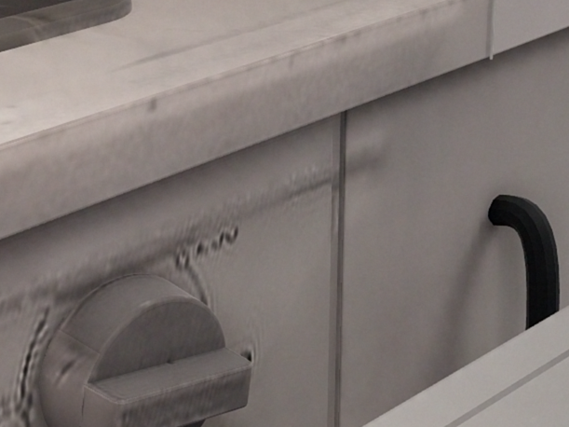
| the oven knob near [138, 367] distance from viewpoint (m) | 0.283 |
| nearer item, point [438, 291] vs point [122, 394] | point [122, 394] |
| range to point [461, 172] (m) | 0.370 |
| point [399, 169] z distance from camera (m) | 0.349 |
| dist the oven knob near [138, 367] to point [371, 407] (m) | 0.108 |
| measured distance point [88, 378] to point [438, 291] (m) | 0.134 |
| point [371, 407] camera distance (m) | 0.374 |
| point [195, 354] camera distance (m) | 0.294 |
